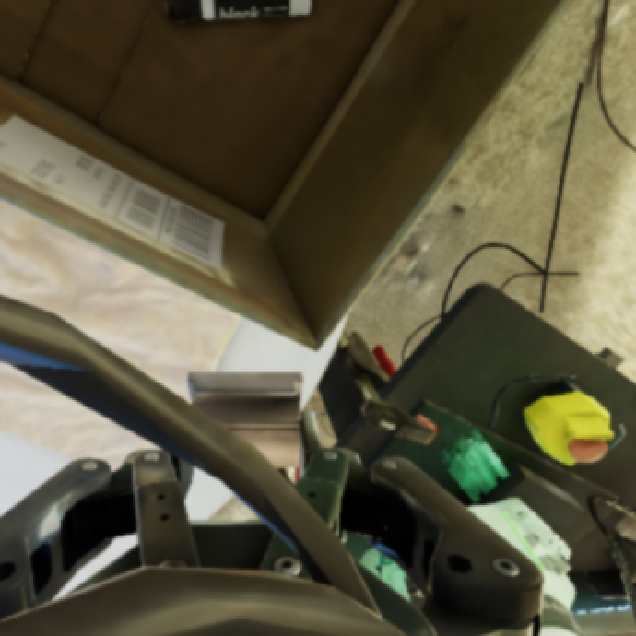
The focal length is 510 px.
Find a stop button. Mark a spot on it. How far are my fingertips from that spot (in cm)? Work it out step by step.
Where the fingertips would meet: at (246, 433), depth ≈ 20.8 cm
Stop button: at (572, 412), depth ≈ 58.8 cm
Ahead = object depth - fingertip depth = 58.8 - 20.8 = 38.0 cm
Right of the fingertips ≈ 36.8 cm
Down from the fingertips ≈ 8.1 cm
Distance = sqrt(ahead^2 + right^2 + down^2) = sqrt(38.0^2 + 36.8^2 + 8.1^2) = 53.5 cm
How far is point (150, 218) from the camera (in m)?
0.324
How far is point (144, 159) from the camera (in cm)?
47.0
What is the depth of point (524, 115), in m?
1.239
